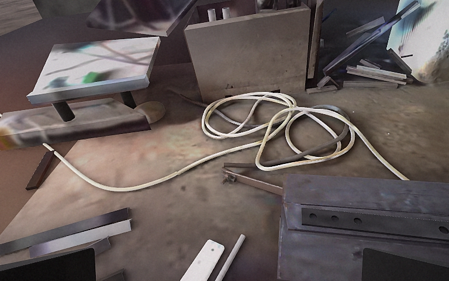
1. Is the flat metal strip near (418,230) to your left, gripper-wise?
No
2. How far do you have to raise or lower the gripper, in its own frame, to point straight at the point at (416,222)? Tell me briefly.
Go 100 millimetres down.
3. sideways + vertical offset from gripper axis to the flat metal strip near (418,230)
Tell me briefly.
Move the gripper 277 millimetres right and 108 millimetres down.
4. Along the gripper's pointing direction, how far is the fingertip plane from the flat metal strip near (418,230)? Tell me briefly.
About 257 millimetres.
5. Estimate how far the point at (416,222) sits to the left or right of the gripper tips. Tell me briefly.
From here, 282 millimetres right.
